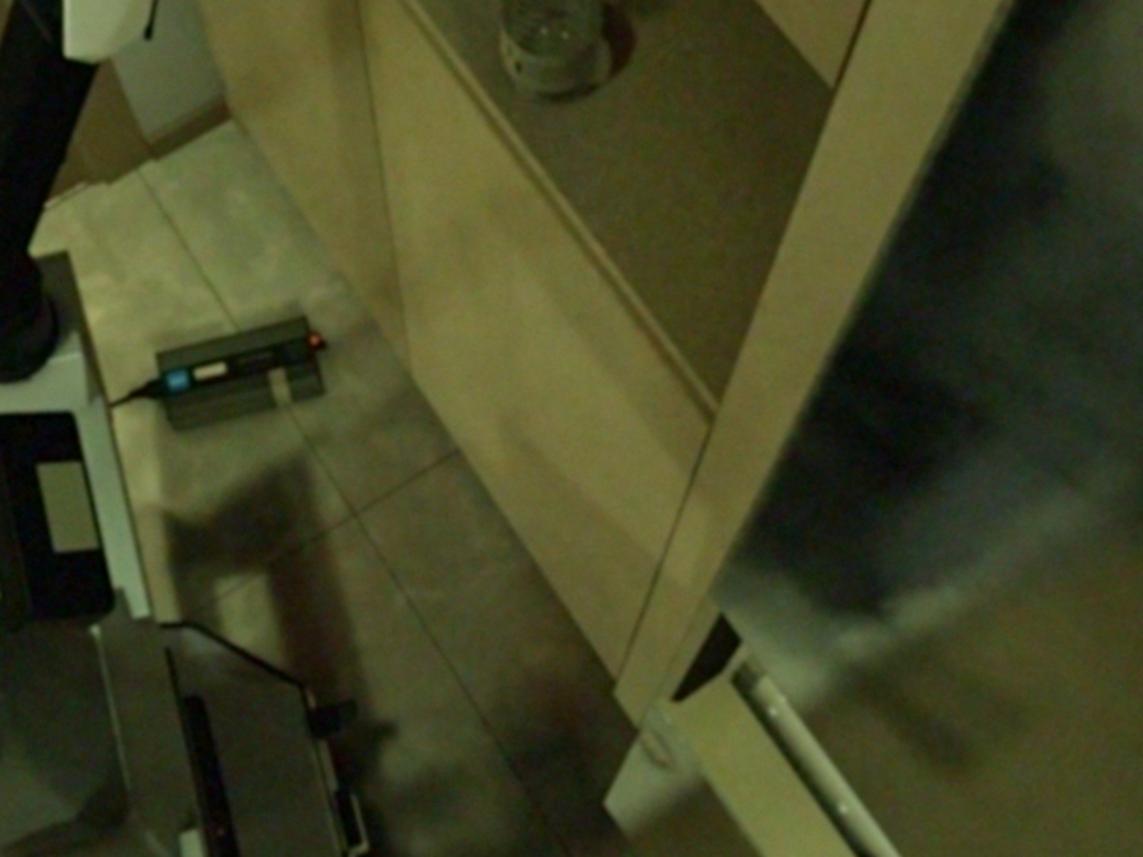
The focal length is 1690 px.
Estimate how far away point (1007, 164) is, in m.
0.41
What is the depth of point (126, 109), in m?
2.26
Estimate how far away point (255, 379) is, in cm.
219.8
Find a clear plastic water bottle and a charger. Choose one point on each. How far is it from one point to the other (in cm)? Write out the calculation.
Clear plastic water bottle: pixel (544, 41), depth ~ 106.4 cm
Charger: pixel (262, 358), depth ~ 220.8 cm
Difference across the image ~ 36.0 cm
Depth difference = 220.8 - 106.4 = 114.4 cm
Straight-line distance = sqrt(difference across the image**2 + depth difference**2) = sqrt(36.0**2 + 114.4**2) = 119.9 cm
